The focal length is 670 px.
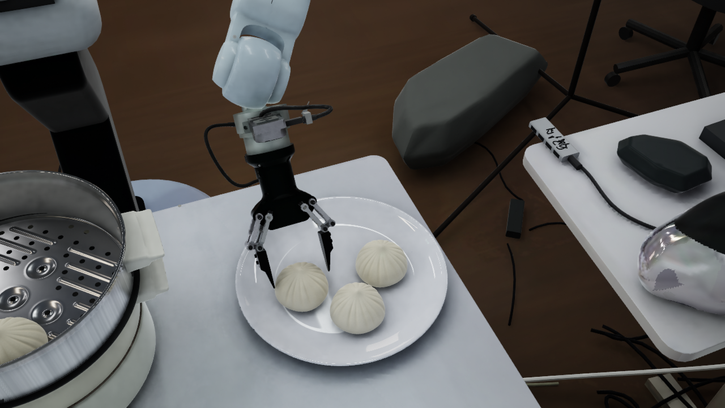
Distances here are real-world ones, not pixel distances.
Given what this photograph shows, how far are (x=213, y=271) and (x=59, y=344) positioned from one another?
0.336 m

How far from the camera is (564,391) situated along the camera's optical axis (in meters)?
1.722

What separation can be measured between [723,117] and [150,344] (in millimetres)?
874

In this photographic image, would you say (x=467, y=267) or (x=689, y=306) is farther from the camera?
(x=467, y=267)

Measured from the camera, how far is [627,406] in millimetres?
1653

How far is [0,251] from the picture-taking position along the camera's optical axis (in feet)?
2.815

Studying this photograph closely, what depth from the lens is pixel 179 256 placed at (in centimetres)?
104.1

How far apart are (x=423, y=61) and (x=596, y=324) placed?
1.333 metres

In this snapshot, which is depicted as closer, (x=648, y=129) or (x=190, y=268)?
(x=648, y=129)

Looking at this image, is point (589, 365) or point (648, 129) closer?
point (648, 129)

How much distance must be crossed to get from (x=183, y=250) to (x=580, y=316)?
124.4 centimetres

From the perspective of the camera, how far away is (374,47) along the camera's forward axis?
2.810 metres

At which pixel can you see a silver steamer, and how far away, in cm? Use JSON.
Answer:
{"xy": [18, 190], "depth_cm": 87.0}

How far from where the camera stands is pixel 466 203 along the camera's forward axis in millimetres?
2091

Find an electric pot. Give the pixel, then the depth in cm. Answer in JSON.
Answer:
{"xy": [141, 361], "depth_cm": 86.2}

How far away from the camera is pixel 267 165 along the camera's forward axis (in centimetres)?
90.8

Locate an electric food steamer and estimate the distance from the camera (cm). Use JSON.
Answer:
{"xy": [148, 275], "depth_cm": 83.9}

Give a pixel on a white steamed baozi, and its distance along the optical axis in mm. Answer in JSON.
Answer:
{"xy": [382, 257], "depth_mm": 977}

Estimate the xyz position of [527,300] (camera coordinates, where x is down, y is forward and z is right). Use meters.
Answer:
(0.275, 1.919, 0.471)

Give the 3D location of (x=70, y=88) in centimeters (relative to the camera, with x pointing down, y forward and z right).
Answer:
(-21.3, 123.5, -53.8)

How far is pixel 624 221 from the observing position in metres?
0.836
